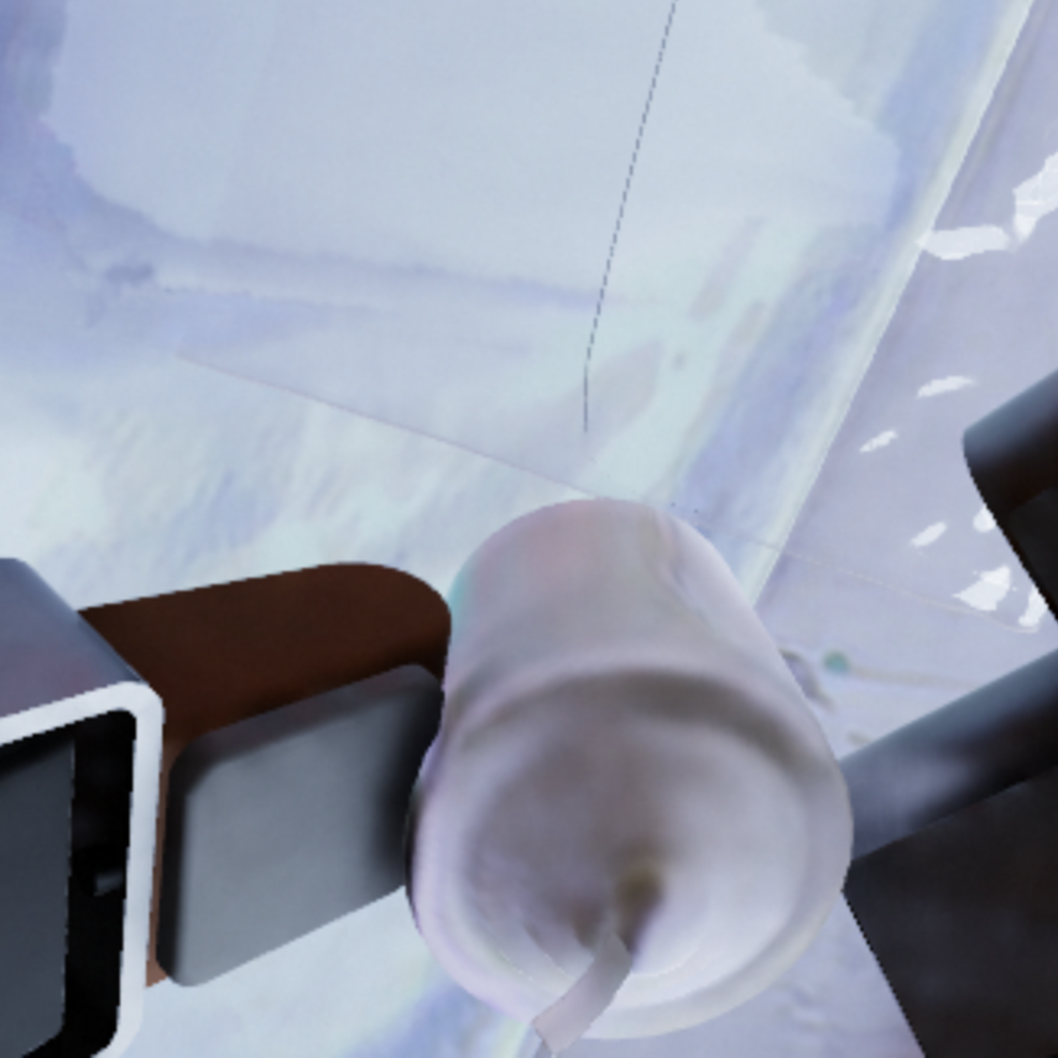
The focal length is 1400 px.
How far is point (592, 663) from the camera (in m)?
0.114
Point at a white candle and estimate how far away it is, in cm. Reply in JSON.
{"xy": [647, 748], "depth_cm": 11.3}
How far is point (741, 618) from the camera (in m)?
0.130
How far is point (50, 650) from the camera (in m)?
0.099
